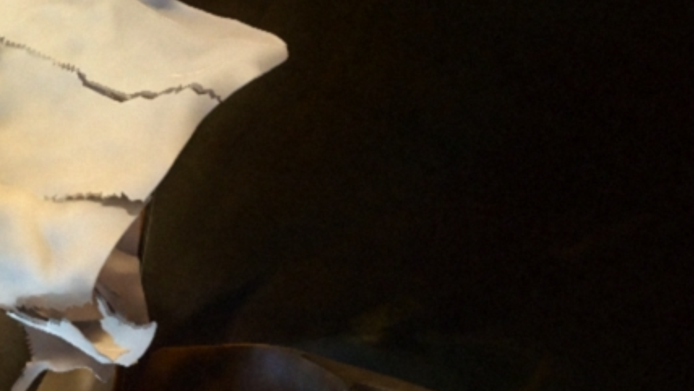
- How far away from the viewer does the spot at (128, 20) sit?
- 26.6 inches
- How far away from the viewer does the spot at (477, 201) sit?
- 46.1 inches
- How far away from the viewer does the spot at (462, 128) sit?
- 46.6 inches
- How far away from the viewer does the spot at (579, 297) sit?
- 46.1 inches
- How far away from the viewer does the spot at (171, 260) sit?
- 43.3 inches
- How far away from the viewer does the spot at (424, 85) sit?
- 46.7 inches
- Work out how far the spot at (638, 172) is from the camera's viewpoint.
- 47.6 inches
